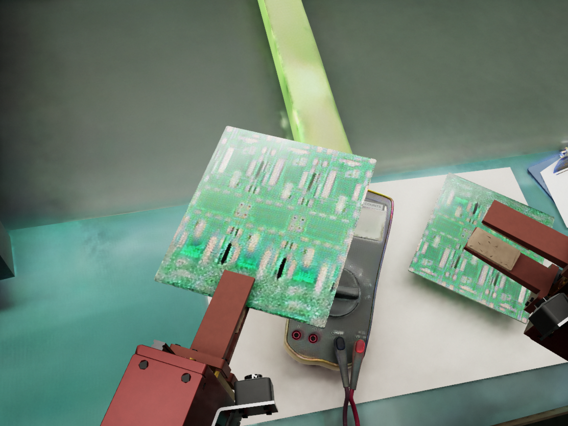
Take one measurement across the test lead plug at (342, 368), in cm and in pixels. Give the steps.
Actual span ≈ 4.5 cm
Opposite edges: (338, 336), (345, 386)
Apparent span = √((345 − 338)² + (386 − 336)²) = 50 px
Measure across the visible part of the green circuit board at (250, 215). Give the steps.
Actual span ≈ 13.1 cm
Opposite edges: (191, 199), (350, 244)
Apparent span = √((350 − 191)² + (244 − 199)²) = 165 px
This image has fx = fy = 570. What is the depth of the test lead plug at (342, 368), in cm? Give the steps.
Distance = focal length × actual span / apparent span = 570 × 4.5 / 50 = 51.3 cm
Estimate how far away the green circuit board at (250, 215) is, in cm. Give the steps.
Distance = focal length × actual span / apparent span = 570 × 13.1 / 165 = 45.3 cm
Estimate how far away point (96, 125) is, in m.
0.69
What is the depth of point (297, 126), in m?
0.67
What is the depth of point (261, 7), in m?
0.81
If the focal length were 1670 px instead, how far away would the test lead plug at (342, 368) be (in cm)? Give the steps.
Distance = focal length × actual span / apparent span = 1670 × 4.5 / 50 = 150.3 cm
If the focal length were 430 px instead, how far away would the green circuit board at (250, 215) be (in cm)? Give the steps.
Distance = focal length × actual span / apparent span = 430 × 13.1 / 165 = 34.1 cm
